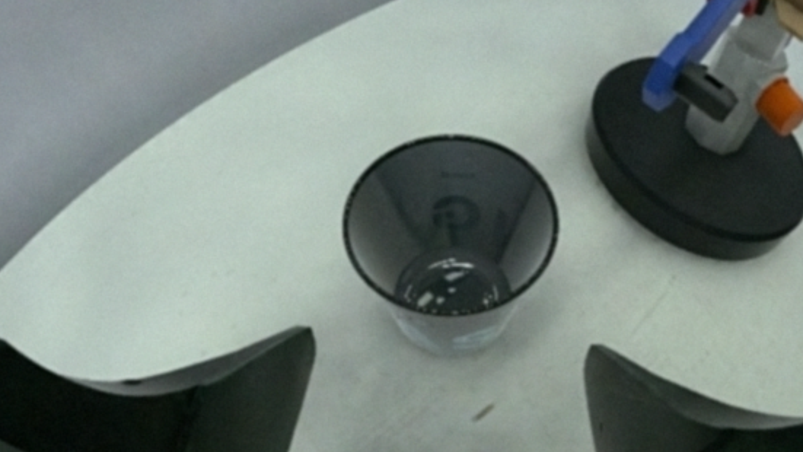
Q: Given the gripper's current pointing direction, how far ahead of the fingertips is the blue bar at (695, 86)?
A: Still 51 millimetres.
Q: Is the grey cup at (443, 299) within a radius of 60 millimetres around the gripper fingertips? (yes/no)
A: No.
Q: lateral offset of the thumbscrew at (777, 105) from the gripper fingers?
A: 190 millimetres right, more or less.
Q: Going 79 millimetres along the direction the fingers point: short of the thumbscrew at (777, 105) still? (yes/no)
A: Yes.
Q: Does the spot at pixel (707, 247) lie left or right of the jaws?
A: Should be right.
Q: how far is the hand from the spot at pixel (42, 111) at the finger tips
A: Estimated at 390 millimetres.
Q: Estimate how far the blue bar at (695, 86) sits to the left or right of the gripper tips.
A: It comes to 81 millimetres right.
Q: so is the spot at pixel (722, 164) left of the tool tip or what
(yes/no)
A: No.
